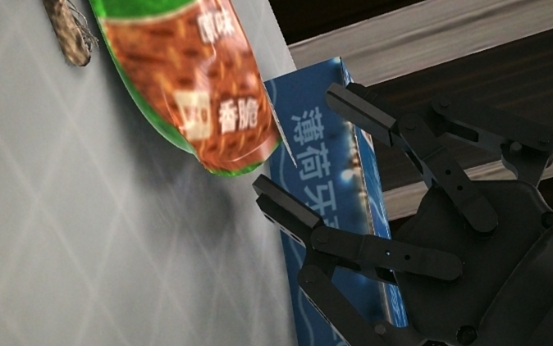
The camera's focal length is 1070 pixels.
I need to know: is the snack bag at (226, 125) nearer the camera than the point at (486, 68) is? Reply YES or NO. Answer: YES
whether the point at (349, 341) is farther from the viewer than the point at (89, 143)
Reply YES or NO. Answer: YES
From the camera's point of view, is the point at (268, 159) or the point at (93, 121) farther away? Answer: My answer is the point at (268, 159).
